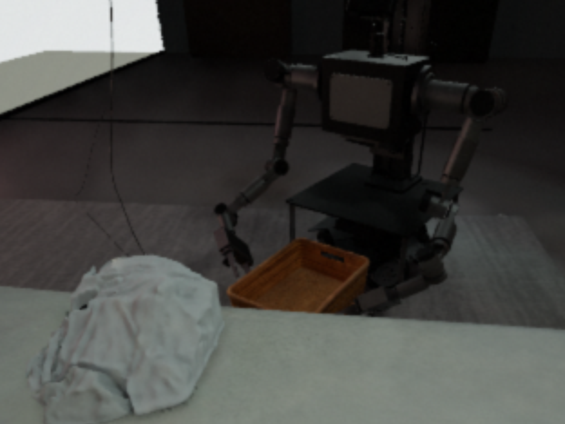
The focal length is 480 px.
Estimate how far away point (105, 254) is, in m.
2.11
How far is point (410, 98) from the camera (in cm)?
144.5
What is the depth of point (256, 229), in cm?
230.6
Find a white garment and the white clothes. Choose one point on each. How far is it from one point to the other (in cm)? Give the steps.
White garment: at (64, 408), depth ~ 72.0 cm
White clothes: at (145, 325), depth ~ 78.5 cm
Offset in the image plane ~ 15.7 cm
Depth offset = 78.5 - 72.0 = 6.5 cm
Distance = sqrt(offset in the image plane**2 + depth offset**2) = sqrt(15.7**2 + 6.5**2) = 17.0 cm
